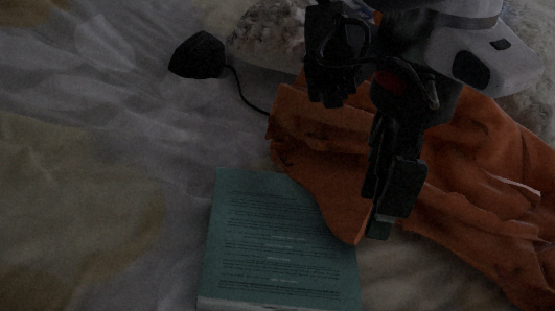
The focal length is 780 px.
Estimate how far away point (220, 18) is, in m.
1.356
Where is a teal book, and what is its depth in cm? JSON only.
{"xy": [271, 239], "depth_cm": 83.8}
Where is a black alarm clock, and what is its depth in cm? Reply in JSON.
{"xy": [192, 53], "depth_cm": 116.8}
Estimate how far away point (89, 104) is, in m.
1.041
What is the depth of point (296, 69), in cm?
115.0
